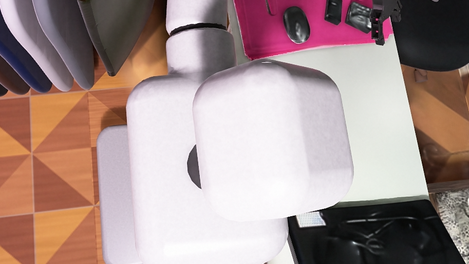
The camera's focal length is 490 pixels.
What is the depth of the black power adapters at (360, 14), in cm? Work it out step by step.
Actual size: about 5.8 cm
Opposite edges: (355, 28), (364, 6)
Apparent size = sqrt((364 - 355)^2 + (28 - 6)^2) = 24 px
Depth = focal length * actual size / apparent size = 490 * 5.8 / 24 = 118.4 cm
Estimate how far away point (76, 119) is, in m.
1.917
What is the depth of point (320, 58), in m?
1.220
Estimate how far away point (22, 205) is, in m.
1.833
